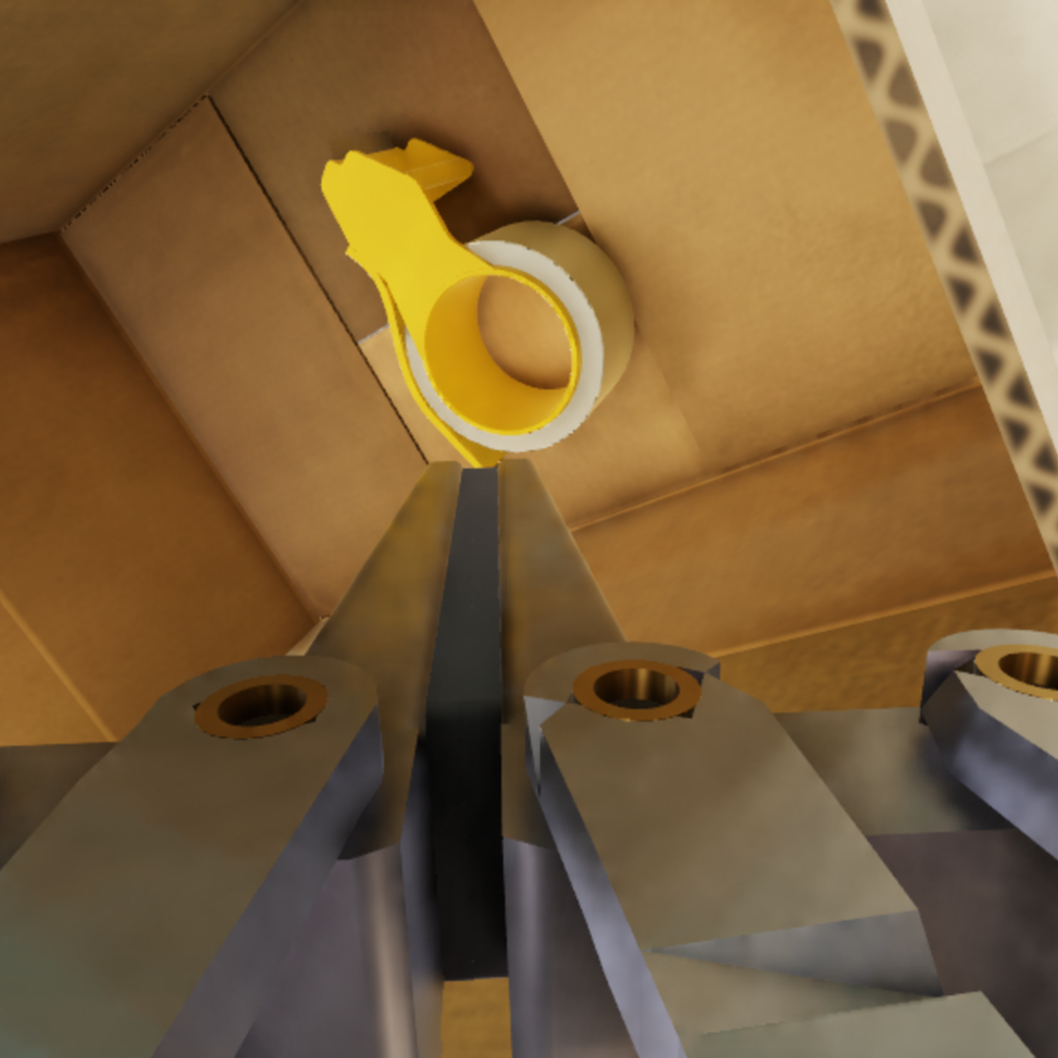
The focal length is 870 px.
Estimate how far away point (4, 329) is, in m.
0.463
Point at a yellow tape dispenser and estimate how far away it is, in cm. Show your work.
Pixel: (434, 289)
Edges: (387, 316), (574, 229)
Size in the image = √((574 − 387)² + (316 − 229)²) = 206 px
True size ≈ 9.2 cm
Depth = focal length × true size / size in the image = 870 × 9.2 / 206 = 38.9 cm
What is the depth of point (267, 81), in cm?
42.0
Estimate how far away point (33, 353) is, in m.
0.473
